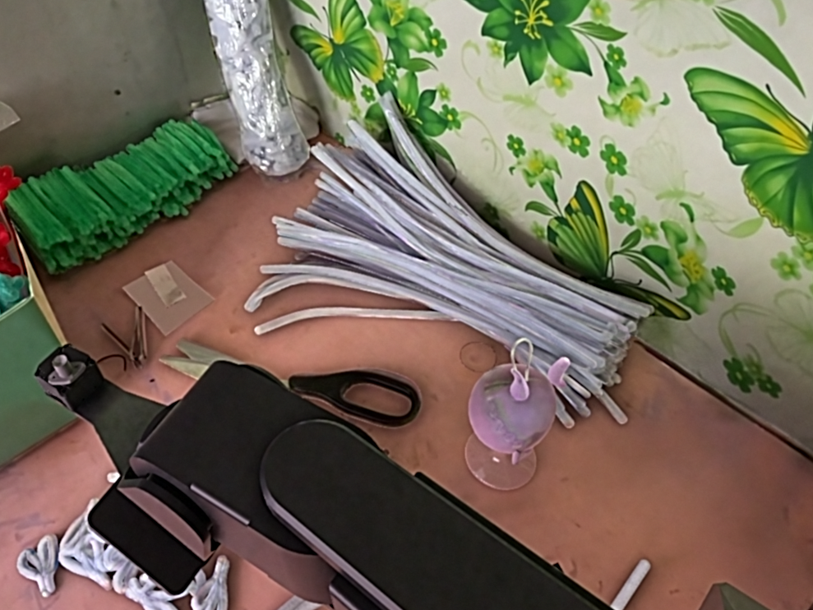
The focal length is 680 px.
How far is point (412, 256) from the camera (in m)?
0.578
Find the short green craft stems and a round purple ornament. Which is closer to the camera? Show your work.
Short green craft stems: pixel (64, 217), depth: about 65.2 cm
Round purple ornament: pixel (506, 425), depth: about 41.9 cm
Compare the depths: 41.9 < 65.2
Closer to the camera: round purple ornament
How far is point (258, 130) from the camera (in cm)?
68.4
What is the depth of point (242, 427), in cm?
28.8
